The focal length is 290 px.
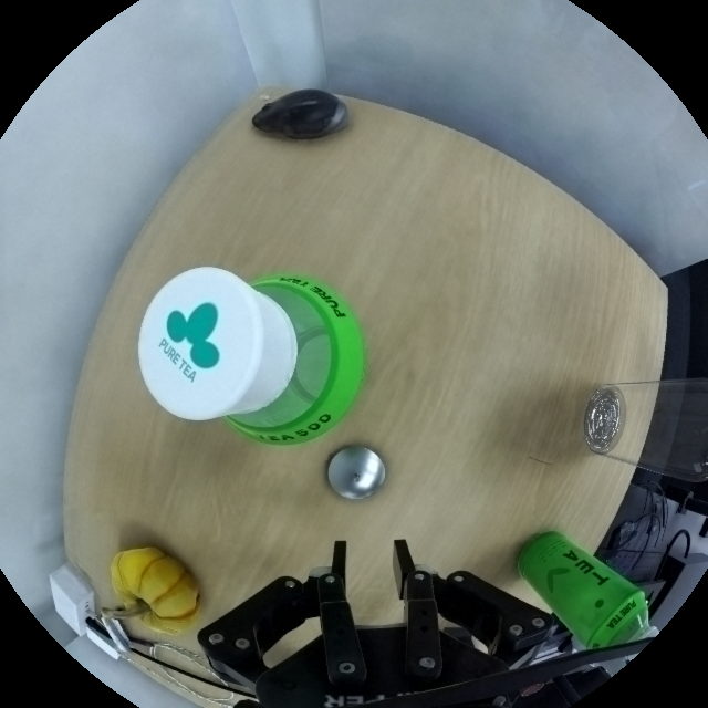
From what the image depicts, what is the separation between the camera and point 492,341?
25.4cm

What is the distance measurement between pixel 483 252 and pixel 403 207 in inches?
3.80

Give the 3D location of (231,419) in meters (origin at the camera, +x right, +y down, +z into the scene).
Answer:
(-0.041, 0.022, 0.087)

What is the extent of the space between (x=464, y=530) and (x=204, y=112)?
27.52 inches

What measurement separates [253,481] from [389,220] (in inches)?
11.52

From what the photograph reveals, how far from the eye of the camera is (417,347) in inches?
10.03

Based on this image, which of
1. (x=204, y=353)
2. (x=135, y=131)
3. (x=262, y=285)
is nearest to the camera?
(x=204, y=353)

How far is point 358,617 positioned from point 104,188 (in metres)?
0.637

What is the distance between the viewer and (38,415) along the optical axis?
0.794ft

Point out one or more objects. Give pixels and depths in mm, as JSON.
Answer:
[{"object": "green bottle", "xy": [562, 559], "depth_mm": 174}, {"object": "small silver lid", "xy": [351, 478], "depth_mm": 231}, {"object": "yellow pumpkin", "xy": [151, 575], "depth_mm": 184}, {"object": "black computer mouse", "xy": [323, 116], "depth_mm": 251}]

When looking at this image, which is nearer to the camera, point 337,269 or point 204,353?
point 204,353

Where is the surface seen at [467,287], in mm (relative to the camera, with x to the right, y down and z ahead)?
(111, -66, 259)

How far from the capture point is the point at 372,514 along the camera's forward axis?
0.241 meters

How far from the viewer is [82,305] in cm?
29.2

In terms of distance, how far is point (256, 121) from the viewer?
0.884 feet

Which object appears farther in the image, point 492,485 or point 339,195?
point 339,195

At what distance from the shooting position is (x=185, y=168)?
28.3 cm

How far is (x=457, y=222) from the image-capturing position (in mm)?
266
